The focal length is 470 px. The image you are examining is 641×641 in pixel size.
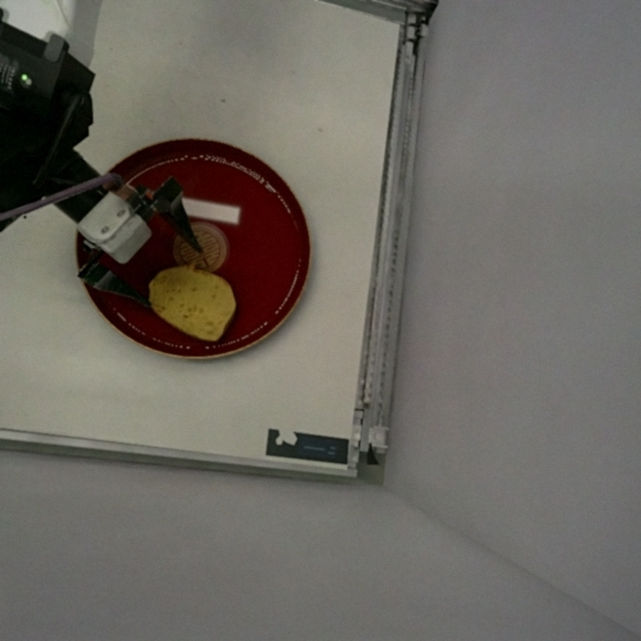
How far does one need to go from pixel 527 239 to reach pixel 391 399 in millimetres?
364

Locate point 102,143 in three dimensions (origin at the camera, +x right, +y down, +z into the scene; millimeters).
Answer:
(-300, -244, 641)

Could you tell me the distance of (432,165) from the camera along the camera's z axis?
69.8 cm

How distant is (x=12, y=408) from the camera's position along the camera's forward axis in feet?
1.872

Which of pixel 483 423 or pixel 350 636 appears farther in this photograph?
pixel 483 423

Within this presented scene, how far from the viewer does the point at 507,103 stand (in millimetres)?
502

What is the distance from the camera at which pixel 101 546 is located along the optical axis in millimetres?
295

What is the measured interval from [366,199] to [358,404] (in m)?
0.304

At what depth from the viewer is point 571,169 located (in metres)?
0.383

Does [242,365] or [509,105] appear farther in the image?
[242,365]

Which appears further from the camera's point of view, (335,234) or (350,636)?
(335,234)

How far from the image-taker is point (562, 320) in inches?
14.41

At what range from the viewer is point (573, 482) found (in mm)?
330

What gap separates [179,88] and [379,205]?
338 mm

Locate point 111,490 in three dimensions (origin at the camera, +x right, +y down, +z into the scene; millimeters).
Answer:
(-203, 165, 451)

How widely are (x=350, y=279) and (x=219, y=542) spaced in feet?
1.385

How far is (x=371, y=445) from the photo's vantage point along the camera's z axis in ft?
2.137

